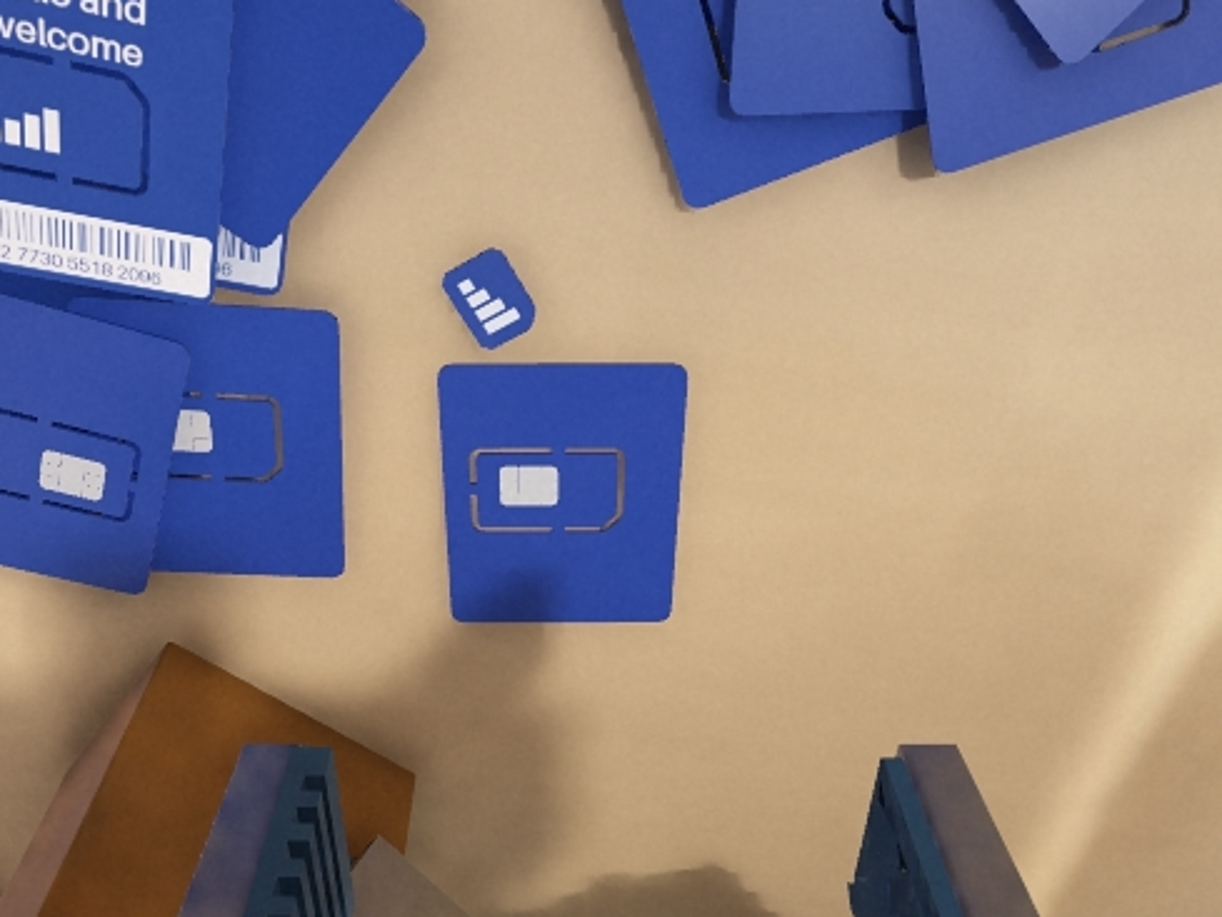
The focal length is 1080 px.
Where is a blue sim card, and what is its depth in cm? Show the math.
Location: (628, 393)
Opposite edges: (445, 492), (679, 492)
Apparent size = 679 − 445 = 234 px
True size ≈ 4.3 cm
Depth = focal length × true size ÷ apparent size = 1080 × 4.3 ÷ 234 = 19.8 cm
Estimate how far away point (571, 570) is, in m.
0.21
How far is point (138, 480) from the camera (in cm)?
19.2
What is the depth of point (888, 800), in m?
0.11
